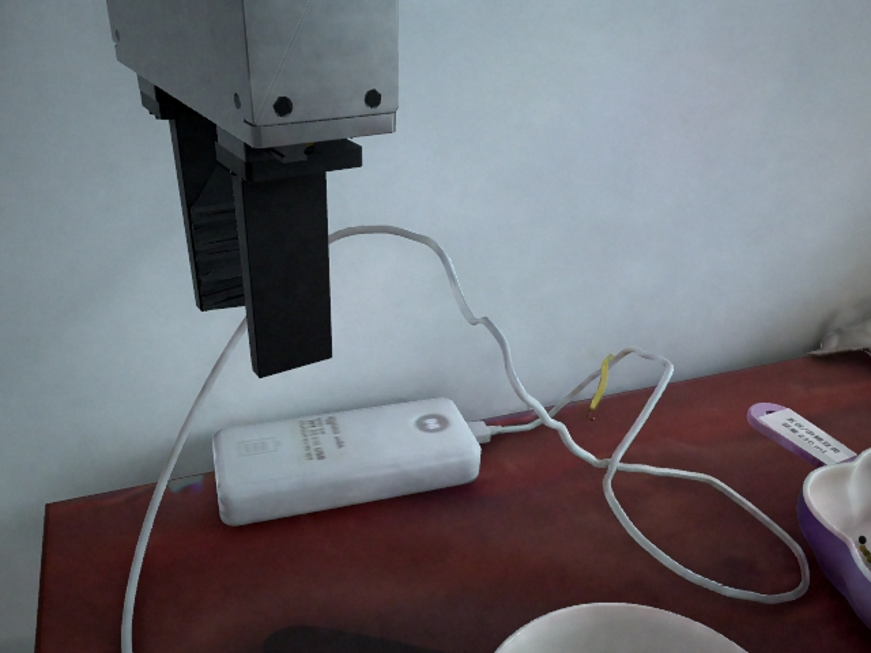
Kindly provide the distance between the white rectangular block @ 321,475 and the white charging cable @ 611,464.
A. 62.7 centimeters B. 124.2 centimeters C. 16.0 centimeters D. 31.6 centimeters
C
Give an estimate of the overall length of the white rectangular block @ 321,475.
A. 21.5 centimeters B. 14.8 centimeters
B
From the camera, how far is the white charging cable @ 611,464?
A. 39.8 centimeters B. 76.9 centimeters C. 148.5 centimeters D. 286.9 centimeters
A
